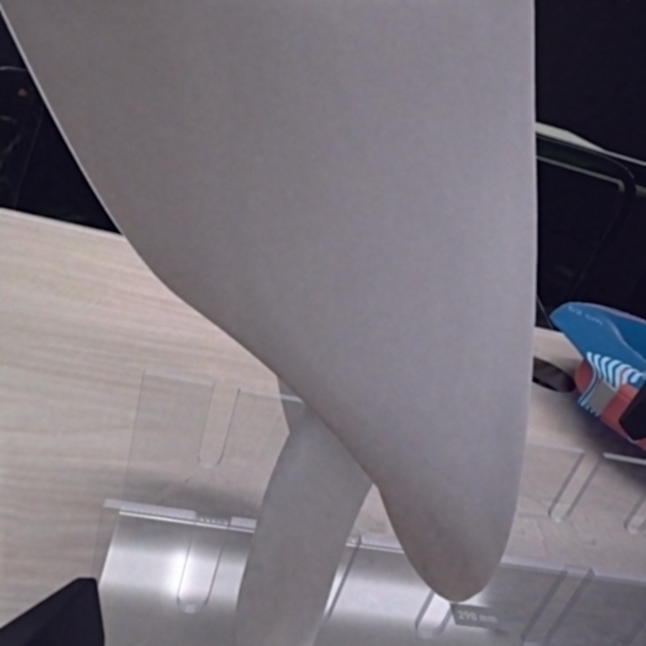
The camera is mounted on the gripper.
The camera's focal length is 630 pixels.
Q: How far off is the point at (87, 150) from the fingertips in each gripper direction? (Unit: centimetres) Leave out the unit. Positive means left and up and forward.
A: [+4.2, +7.0, +1.0]
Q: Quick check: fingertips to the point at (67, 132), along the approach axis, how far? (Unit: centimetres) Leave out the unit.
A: 1.1
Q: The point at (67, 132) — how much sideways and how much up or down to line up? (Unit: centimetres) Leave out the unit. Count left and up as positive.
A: [+4.5, +7.2]
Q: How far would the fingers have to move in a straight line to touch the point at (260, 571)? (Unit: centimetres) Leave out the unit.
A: 2.8
